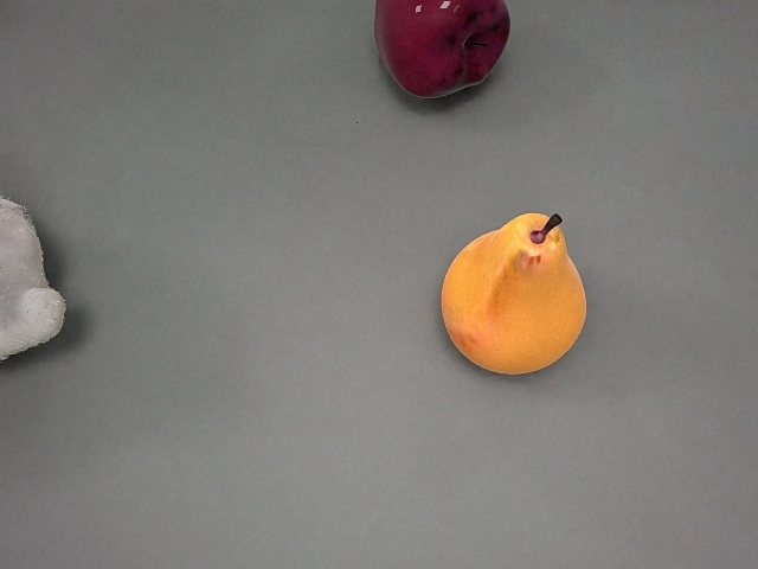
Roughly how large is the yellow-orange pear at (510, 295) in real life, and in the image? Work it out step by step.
Actual size ≈ 7.1 cm
Endpoints: (491, 232), (534, 370)
Size in pixels = √((534 − 491)² + (370 − 232)²) = 145 px
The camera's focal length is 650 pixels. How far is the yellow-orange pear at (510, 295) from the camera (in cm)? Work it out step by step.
Distance from the camera = focal length × actual size ÷ size in pixels = 650 × 7.1 ÷ 145 = 31.8 cm
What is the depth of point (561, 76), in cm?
41.6
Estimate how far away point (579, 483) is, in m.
0.323
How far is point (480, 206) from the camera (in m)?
0.387
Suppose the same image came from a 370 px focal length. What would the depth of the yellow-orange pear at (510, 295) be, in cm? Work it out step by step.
Distance from the camera = focal length × actual size ÷ size in pixels = 370 × 7.1 ÷ 145 = 18.1 cm
